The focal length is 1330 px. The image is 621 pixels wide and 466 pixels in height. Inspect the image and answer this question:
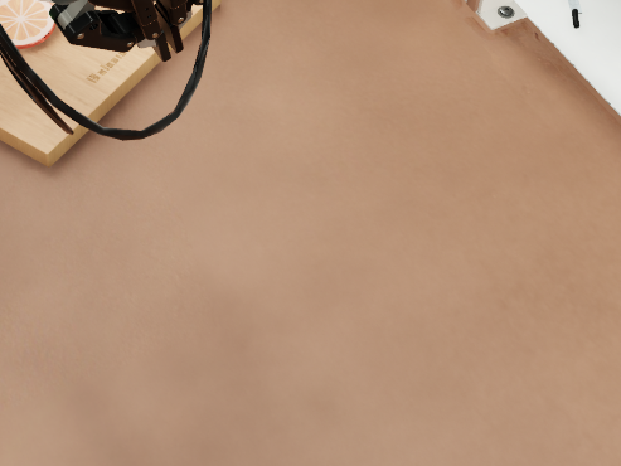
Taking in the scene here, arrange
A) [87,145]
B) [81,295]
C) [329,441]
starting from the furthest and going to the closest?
[87,145] → [81,295] → [329,441]

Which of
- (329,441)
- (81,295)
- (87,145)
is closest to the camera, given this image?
(329,441)

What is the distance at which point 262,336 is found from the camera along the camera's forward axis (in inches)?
37.99

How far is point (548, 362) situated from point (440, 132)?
230 millimetres

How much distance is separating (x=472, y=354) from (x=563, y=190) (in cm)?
18.1

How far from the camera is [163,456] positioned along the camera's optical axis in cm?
90.1

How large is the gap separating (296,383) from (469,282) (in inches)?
6.33

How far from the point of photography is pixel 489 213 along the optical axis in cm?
104.9

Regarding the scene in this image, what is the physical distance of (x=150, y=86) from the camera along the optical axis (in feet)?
3.635

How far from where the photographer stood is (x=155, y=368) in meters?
0.943

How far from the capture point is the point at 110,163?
3.461ft

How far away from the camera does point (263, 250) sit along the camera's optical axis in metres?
1.013

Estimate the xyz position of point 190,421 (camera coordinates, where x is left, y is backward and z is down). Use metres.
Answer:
(0.083, -0.919, 0.130)

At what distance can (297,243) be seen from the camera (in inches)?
40.09

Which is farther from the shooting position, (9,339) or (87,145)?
(87,145)

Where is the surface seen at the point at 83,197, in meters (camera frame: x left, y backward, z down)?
(0.176, -1.032, -0.028)

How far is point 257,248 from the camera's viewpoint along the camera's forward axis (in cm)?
101.3

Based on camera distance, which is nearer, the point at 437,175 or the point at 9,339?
the point at 9,339

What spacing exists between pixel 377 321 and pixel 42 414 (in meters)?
0.249

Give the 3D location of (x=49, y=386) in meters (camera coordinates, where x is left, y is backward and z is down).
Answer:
(0.182, -0.929, 0.107)

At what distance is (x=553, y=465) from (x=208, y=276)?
28.7cm

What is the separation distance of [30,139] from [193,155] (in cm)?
12.7

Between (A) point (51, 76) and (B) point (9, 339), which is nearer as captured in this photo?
(B) point (9, 339)
